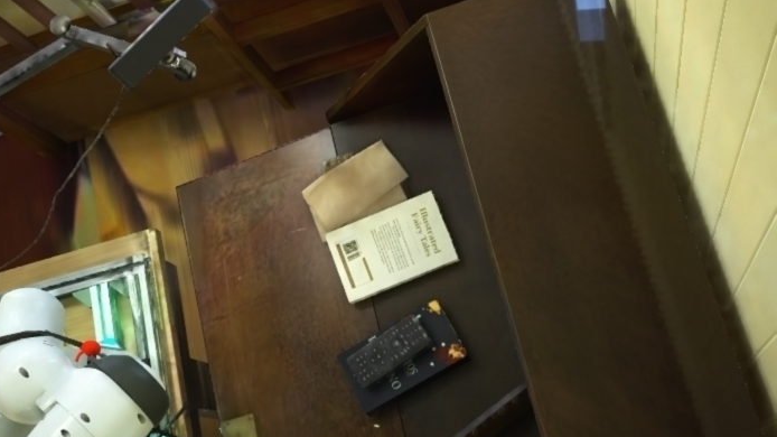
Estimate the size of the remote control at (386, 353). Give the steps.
Physical span: about 13.6 cm
Endpoints: (355, 375), (424, 328)
Span in the image = sqrt((424 - 355)^2 + (375 - 328)^2) = 83 px
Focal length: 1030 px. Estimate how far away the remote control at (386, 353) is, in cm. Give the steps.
Distance from the camera = focal length * physical span / span in the image = 1030 * 13.6 / 83 = 168.8 cm
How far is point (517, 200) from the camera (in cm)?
146.6
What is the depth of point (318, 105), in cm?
278.6
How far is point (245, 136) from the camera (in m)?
2.820
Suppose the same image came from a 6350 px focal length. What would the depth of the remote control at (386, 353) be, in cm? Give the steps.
Distance from the camera = focal length * physical span / span in the image = 6350 * 13.6 / 83 = 1040.5 cm
